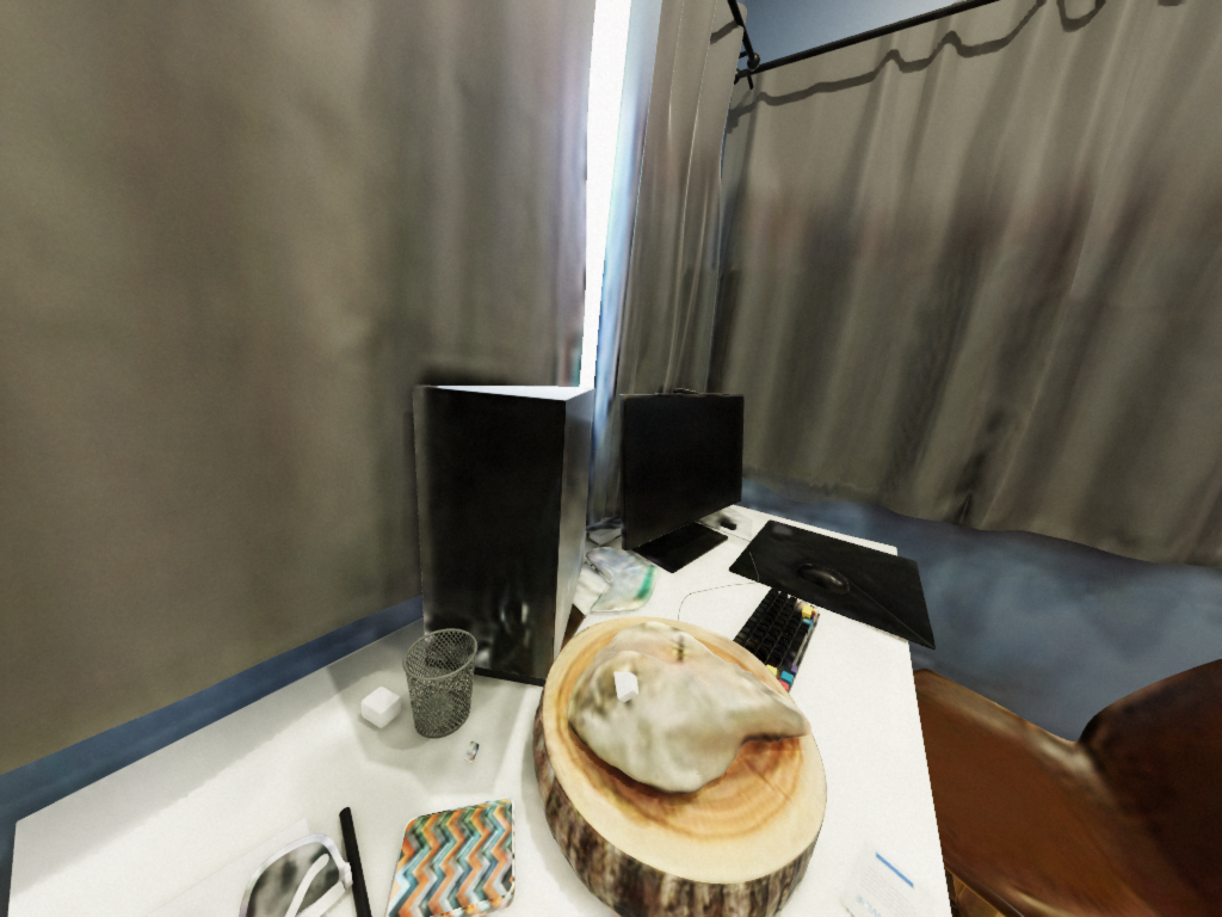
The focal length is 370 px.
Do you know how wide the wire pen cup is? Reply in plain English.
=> Roughly 80 mm.
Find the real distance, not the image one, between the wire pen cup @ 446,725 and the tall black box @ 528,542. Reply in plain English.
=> Straight line: 244 mm.
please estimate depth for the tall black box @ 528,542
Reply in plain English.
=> 497 mm, roughly.
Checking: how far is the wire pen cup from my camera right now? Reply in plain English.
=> That's 463 mm.
